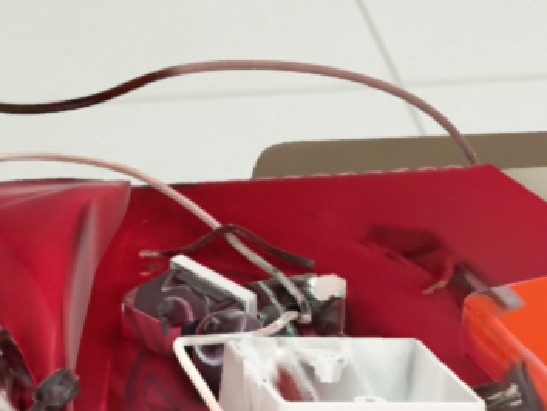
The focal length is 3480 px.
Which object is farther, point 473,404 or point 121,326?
point 121,326

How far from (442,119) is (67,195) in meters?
0.308

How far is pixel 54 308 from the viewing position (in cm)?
134.2

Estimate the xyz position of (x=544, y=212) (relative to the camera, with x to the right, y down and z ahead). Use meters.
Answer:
(0.119, 0.003, 1.530)

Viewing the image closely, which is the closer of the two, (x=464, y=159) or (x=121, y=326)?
(x=121, y=326)

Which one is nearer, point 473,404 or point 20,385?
point 473,404

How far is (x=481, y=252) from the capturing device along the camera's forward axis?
1.496 m

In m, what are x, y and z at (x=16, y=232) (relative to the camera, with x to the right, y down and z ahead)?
(-0.104, 0.011, 1.403)

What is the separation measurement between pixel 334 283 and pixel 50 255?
5.48 inches

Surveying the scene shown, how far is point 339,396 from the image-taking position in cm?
133.7

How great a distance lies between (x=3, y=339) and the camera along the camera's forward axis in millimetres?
1381

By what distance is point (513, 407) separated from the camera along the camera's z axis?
137.1 cm

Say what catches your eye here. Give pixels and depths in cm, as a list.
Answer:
- white cable (306, 317): 139.4 cm

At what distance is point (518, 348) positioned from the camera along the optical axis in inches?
54.11

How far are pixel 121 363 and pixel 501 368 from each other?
0.504 ft

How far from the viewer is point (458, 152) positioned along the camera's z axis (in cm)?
228.0

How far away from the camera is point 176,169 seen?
3.233 metres

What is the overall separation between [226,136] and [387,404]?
2.059m
